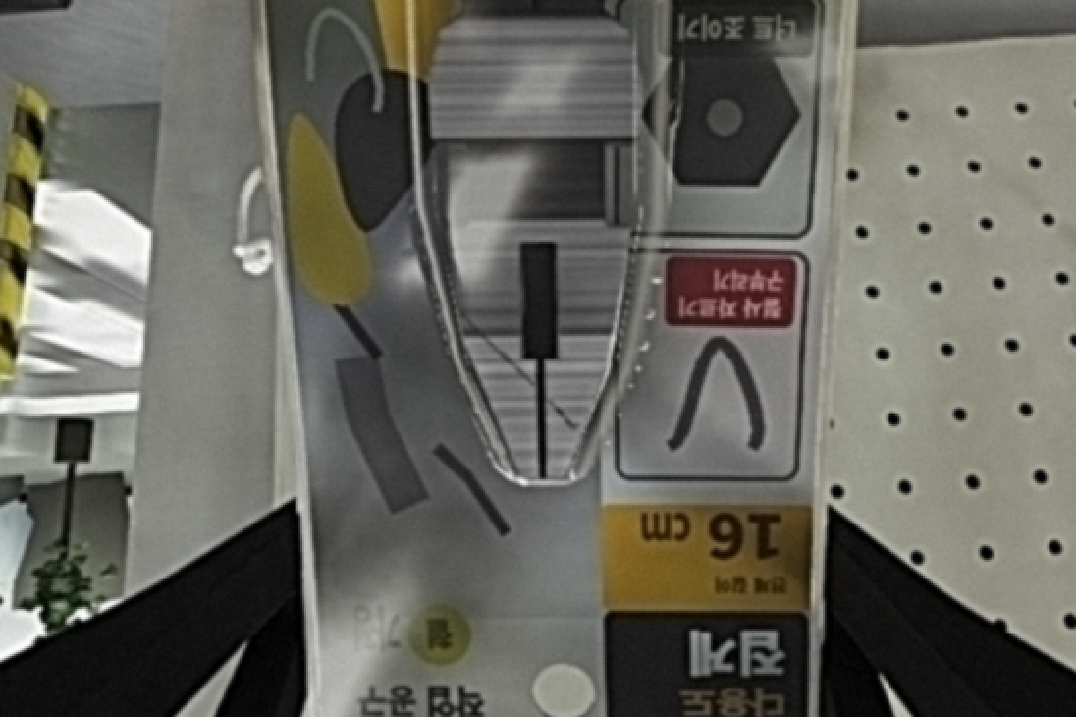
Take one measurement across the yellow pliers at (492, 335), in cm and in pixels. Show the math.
Physical span ≈ 7.1 cm
Endpoints: (281, 335), (835, 335)
Span in the image = 835 - 281 = 554 px
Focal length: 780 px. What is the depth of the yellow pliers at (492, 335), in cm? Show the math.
Depth = focal length * physical span / span in the image = 780 * 7.1 / 554 = 10.0 cm
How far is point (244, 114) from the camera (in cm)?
40.9
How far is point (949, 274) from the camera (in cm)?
35.3
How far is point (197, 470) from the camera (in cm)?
36.3
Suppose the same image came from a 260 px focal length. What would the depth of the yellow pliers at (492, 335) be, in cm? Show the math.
Depth = focal length * physical span / span in the image = 260 * 7.1 / 554 = 3.3 cm
